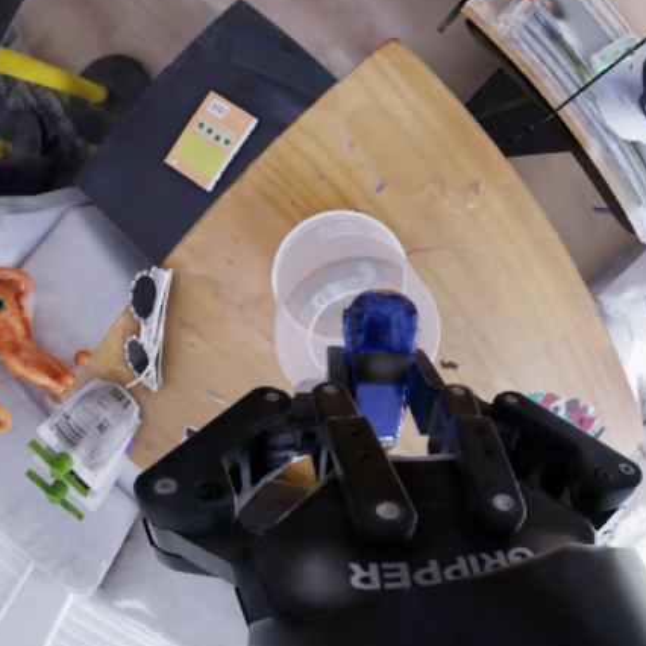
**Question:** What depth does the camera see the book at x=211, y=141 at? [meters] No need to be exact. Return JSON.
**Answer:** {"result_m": 0.75}

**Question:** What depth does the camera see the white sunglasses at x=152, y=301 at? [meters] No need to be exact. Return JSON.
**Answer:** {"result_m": 0.31}

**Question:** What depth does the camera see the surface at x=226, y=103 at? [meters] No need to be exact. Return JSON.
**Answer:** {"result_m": 0.72}

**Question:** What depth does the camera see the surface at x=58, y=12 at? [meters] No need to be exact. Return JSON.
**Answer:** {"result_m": 0.88}

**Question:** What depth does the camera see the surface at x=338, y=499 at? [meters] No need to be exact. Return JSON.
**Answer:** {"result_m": 0.08}

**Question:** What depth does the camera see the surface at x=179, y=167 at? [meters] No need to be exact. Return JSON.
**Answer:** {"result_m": 0.76}

